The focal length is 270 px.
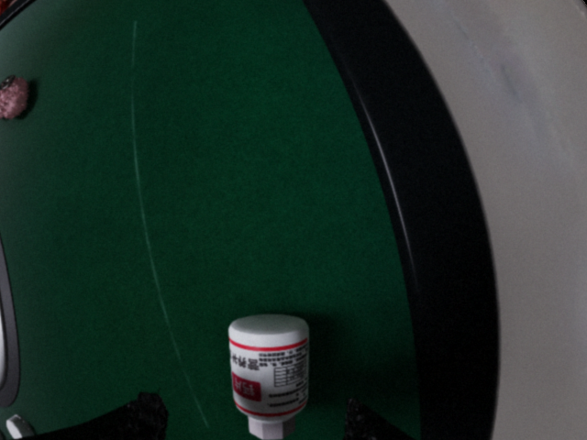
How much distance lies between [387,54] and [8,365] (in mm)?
385

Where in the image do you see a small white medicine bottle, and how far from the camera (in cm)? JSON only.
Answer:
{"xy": [278, 358], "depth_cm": 9.4}

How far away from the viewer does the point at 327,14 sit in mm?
145

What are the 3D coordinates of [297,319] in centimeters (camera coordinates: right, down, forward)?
(0.2, 4.5, 11.6)

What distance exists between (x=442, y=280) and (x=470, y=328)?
0.134 feet

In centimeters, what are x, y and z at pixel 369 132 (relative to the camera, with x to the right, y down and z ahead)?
(4.2, -4.9, 13.9)

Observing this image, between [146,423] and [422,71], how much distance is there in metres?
0.230

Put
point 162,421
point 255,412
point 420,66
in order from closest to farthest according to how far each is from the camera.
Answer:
point 162,421 → point 255,412 → point 420,66

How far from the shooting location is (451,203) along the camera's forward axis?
0.443ft

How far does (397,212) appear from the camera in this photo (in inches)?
5.25

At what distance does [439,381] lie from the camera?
0.122m

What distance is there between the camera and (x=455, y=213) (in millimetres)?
135

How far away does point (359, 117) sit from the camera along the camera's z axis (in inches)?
5.72

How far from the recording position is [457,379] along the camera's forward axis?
12.3 centimetres

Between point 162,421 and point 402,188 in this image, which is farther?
point 402,188

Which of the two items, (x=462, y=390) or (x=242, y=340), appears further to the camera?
(x=462, y=390)

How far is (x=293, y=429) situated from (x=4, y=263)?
241 mm

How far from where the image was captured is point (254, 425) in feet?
0.322
